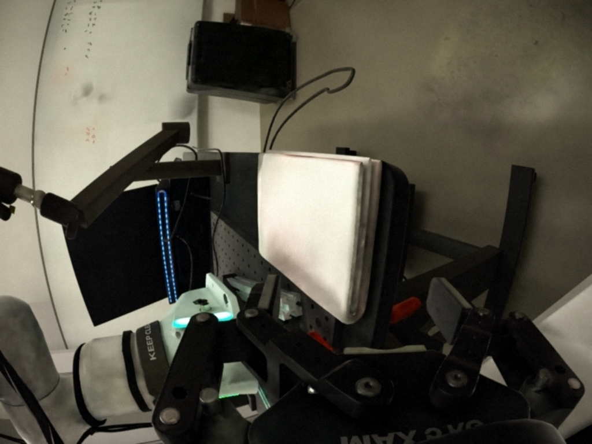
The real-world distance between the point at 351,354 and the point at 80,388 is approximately 349 mm.
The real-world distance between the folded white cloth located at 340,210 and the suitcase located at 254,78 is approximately 1587 mm.
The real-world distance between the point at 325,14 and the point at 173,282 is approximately 1537 mm.
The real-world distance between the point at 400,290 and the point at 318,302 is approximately 286 mm.
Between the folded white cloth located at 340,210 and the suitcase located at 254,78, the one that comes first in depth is the folded white cloth.
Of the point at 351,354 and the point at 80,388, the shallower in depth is the point at 351,354.
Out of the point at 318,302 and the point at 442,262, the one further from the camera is the point at 442,262.
